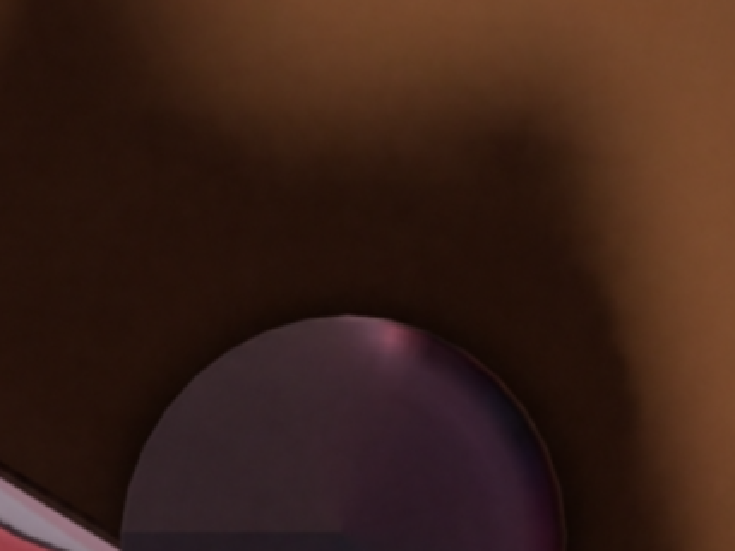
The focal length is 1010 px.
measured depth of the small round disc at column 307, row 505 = 12.4 centimetres
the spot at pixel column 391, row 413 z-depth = 12.6 centimetres
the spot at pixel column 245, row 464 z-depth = 12.6 centimetres
